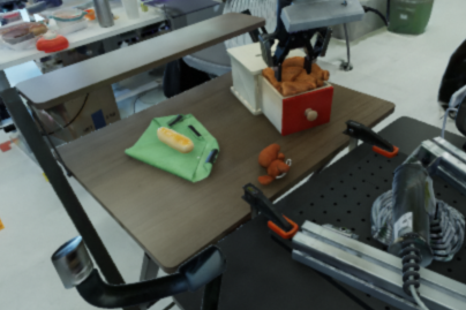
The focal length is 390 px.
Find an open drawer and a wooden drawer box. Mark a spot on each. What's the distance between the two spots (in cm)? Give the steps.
Open drawer: pixel (300, 113), depth ~ 78.4 cm
Wooden drawer box: pixel (245, 68), depth ~ 84.5 cm
Gap in the image plane ~ 15.2 cm
Depth gap = 84.5 - 78.4 = 6.1 cm
Total distance = sqrt(gap in the image plane**2 + depth gap**2) = sqrt(15.2**2 + 6.1**2) = 16.4 cm
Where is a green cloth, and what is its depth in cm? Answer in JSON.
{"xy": [166, 161], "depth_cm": 72.9}
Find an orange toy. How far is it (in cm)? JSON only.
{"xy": [291, 69], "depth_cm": 80.2}
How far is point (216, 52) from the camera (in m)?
1.875
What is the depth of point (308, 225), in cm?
51.4
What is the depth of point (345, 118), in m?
0.844
